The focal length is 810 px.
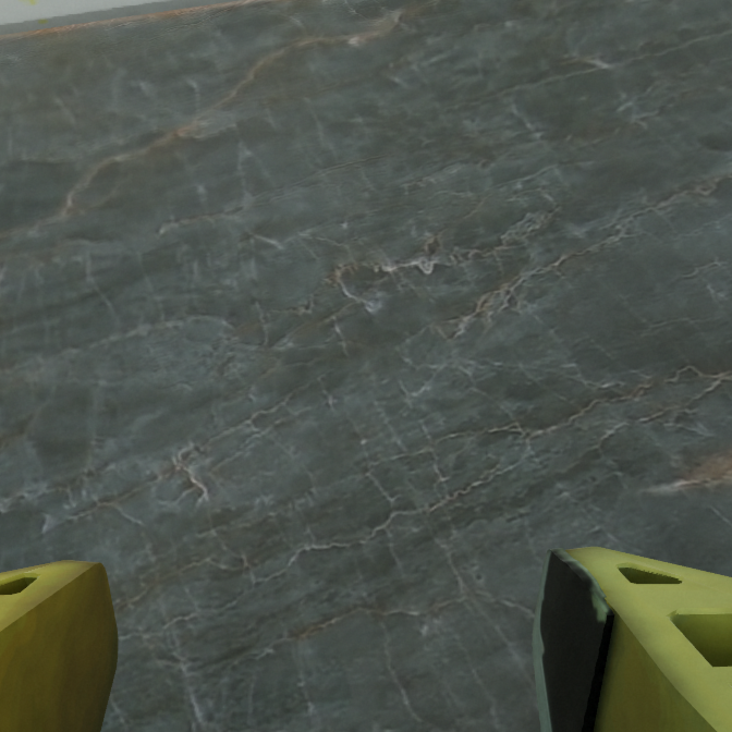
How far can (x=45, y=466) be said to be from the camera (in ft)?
0.836

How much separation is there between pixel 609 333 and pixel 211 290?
13.9 cm

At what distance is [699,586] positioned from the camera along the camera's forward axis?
0.074 m

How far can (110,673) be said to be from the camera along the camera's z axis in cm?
9.0

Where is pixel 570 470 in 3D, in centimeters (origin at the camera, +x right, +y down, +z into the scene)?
(5.7, 2.9, 22.5)

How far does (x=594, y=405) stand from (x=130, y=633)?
145mm

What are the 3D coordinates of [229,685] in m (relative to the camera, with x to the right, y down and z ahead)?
(-0.034, 0.080, 0.198)

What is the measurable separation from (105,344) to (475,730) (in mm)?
182

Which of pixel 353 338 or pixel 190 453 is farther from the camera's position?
pixel 353 338

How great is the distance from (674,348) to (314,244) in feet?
0.436

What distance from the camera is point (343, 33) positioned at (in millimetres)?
405

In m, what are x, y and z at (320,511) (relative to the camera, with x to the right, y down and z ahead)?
(-0.013, 0.041, 0.228)

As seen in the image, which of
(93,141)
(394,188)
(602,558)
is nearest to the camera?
(602,558)

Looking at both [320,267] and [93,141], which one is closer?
[320,267]

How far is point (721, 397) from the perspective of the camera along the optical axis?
233 millimetres

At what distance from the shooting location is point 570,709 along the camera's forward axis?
0.077 m

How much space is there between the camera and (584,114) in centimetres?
33.2

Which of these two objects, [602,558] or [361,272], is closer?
[602,558]

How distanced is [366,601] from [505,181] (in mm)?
175

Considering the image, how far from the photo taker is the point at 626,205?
0.962 ft

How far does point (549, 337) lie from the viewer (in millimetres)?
258

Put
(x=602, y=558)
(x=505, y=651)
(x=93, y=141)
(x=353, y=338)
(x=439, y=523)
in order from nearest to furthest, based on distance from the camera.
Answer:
(x=602, y=558) < (x=505, y=651) < (x=439, y=523) < (x=353, y=338) < (x=93, y=141)

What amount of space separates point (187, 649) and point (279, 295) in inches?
5.12
